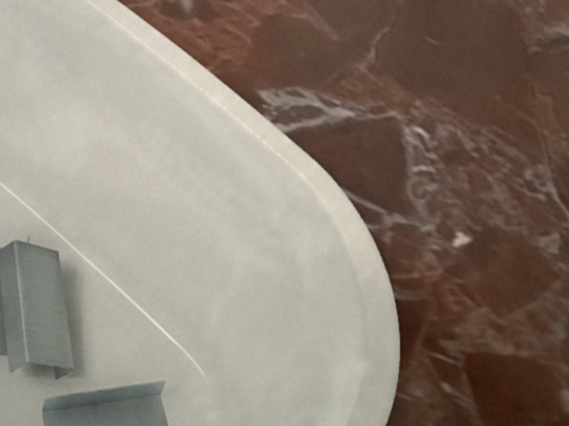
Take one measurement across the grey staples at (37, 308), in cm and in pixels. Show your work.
True size ≈ 1.4 cm
Edge pixels: (4, 312), (66, 306)
Apparent size = √((66 − 4)² + (312 − 306)²) = 62 px
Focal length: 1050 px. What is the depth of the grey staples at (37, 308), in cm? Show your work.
Depth = focal length × true size / apparent size = 1050 × 1.4 / 62 = 23.7 cm
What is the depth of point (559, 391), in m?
0.270
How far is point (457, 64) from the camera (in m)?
0.352
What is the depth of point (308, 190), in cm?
20.4
